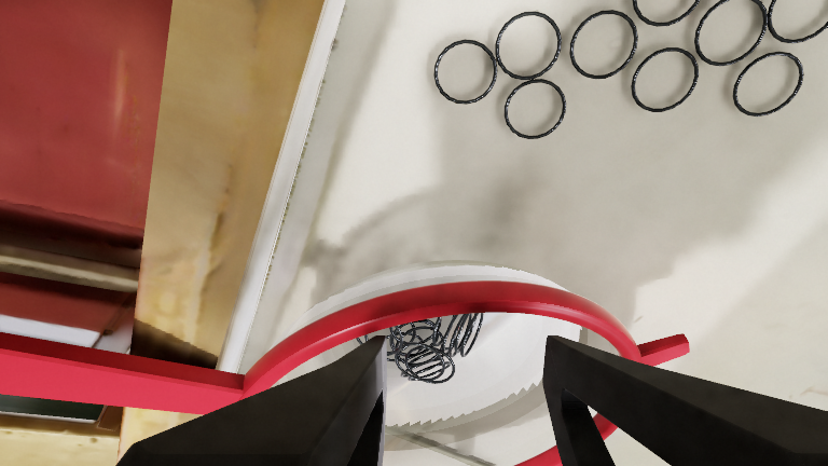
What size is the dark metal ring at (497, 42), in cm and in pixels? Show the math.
True size ≈ 1.9 cm
Opposite edges: (528, 12), (528, 79)
Size in the image = 79 - 12 = 67 px
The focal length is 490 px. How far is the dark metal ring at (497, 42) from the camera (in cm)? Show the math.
Distance = focal length × true size / size in the image = 490 × 1.9 / 67 = 13.9 cm
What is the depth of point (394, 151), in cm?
16.3
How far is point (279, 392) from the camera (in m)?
0.068
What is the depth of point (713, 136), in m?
0.155
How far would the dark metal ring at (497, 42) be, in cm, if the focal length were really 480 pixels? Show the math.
Distance = focal length × true size / size in the image = 480 × 1.9 / 67 = 13.6 cm
